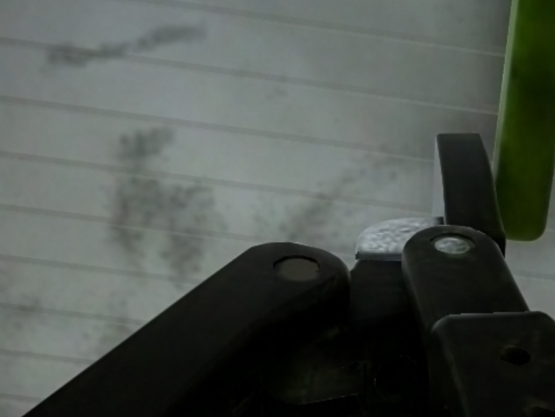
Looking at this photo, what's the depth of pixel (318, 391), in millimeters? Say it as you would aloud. one hundred nineteen millimetres
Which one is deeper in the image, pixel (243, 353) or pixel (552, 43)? pixel (552, 43)
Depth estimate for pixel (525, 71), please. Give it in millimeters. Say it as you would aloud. one hundred fifty-one millimetres
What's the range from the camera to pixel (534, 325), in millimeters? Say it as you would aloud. ninety-seven millimetres
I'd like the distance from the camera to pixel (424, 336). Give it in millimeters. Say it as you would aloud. one hundred eight millimetres
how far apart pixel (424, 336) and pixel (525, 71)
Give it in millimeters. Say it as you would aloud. fifty-nine millimetres
